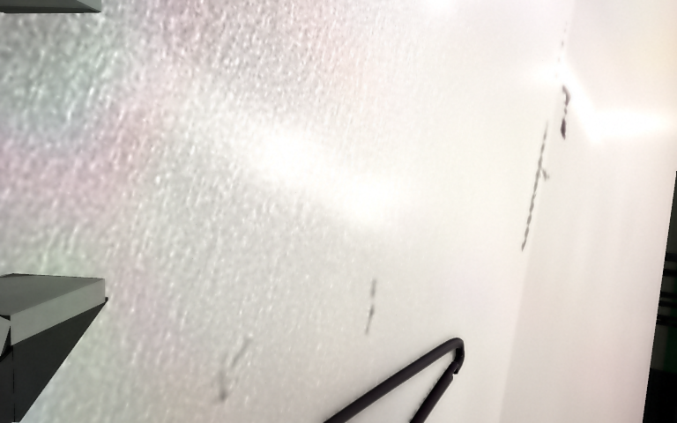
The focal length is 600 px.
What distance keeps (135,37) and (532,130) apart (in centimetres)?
65.7

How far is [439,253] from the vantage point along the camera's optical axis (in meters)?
0.660

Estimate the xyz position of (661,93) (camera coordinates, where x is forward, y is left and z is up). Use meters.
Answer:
(1.638, -0.888, 0.324)

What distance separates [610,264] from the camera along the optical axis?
131.3 cm

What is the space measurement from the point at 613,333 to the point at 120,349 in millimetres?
1308

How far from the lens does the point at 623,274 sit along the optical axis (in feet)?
4.690

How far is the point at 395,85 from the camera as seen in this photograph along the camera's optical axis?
56.2 cm

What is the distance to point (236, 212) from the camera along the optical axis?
16.27 inches

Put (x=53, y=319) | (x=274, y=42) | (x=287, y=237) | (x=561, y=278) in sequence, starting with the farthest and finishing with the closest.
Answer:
(x=561, y=278) → (x=287, y=237) → (x=274, y=42) → (x=53, y=319)

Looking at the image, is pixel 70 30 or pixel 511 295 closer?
pixel 70 30

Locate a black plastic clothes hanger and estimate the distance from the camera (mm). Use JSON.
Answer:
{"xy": [401, 374], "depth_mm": 598}

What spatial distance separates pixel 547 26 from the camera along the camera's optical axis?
0.880m

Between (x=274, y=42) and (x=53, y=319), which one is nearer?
(x=53, y=319)

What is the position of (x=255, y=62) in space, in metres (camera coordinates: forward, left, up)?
(0.416, 0.058, 0.104)

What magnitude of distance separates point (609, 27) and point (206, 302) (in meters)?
1.059

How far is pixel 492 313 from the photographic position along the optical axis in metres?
0.795

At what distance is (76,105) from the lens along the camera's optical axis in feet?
1.036

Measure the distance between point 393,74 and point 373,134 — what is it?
0.065m
